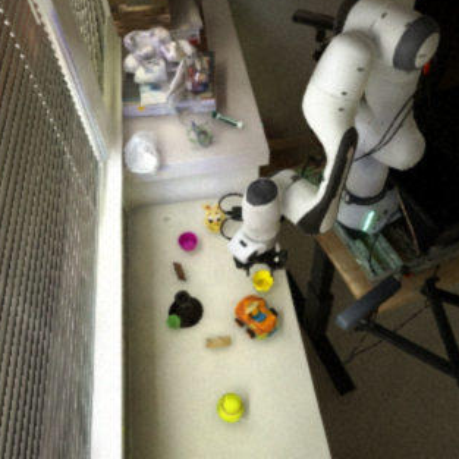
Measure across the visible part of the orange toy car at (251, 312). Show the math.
Physical span ≈ 11.7 cm
Opposite edges: (240, 301), (272, 333)
Apparent span = √((272 - 240)² + (333 - 301)²) = 45 px
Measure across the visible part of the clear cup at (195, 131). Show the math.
Physical span ≈ 12.8 cm
Opposite edges: (195, 104), (195, 149)
Apparent span = 149 - 104 = 45 px
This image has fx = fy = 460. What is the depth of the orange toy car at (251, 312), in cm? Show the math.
Depth = focal length × physical span / apparent span = 460 × 11.7 / 45 = 119.6 cm
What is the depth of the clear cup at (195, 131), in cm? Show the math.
Depth = focal length × physical span / apparent span = 460 × 12.8 / 45 = 130.8 cm
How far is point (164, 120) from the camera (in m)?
1.434
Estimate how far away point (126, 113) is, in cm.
143.4
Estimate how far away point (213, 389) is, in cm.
114.9
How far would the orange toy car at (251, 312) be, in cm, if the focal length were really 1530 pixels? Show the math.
Depth = focal length × physical span / apparent span = 1530 × 11.7 / 45 = 397.8 cm
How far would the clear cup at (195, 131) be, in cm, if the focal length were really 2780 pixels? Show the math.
Depth = focal length × physical span / apparent span = 2780 × 12.8 / 45 = 790.8 cm
